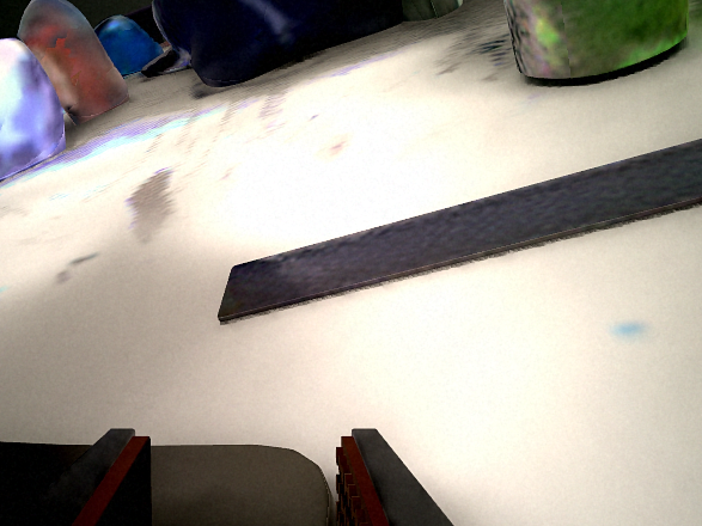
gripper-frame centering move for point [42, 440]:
Left: 60 millimetres, then down: 13 millimetres.
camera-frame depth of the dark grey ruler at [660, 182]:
169 millimetres.
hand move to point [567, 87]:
Right: 128 millimetres, then up: 106 millimetres, then forward: 150 millimetres.
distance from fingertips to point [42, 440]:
90 millimetres.
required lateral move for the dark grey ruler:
Right.
